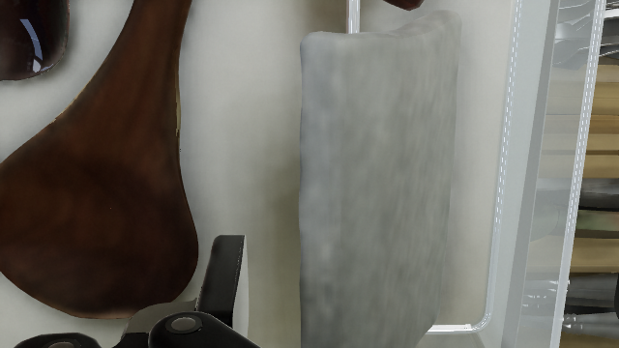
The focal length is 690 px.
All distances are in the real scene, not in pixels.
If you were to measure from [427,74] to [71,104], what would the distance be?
0.106 metres

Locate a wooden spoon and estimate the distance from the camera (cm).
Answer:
(80,196), 22.2 cm

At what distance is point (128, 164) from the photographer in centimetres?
21.6

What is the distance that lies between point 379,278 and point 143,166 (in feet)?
0.279

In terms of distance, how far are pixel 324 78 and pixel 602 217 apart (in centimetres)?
31.9

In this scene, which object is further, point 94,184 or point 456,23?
point 94,184

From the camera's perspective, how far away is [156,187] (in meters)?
0.215

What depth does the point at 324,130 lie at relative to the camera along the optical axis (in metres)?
0.150

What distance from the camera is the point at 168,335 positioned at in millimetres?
107

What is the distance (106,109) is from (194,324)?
115 mm

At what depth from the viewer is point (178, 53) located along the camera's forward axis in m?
0.202

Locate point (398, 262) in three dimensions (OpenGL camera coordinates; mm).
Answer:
(24, -24, -185)

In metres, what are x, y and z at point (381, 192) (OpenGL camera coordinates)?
(0.017, -0.005, -0.167)

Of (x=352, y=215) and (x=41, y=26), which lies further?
(x=41, y=26)

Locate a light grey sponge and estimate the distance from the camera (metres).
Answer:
[364, 270], 0.168 metres

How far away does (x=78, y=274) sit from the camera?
8.94 inches

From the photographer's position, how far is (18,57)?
20.9 cm

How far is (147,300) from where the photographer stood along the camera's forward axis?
225 mm

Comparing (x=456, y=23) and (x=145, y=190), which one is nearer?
(x=456, y=23)
